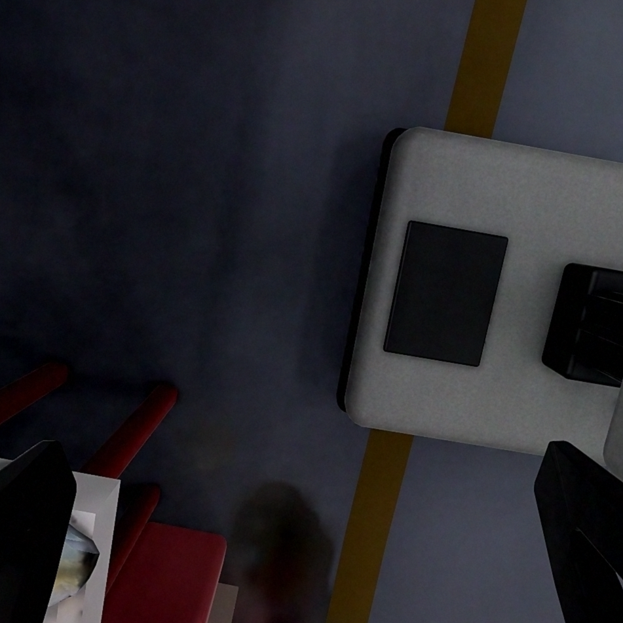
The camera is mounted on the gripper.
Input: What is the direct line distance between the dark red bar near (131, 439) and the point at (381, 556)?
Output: 23.4 inches.
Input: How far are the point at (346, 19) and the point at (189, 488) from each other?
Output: 35.8 inches.
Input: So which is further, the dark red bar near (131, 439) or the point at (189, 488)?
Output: The point at (189, 488).
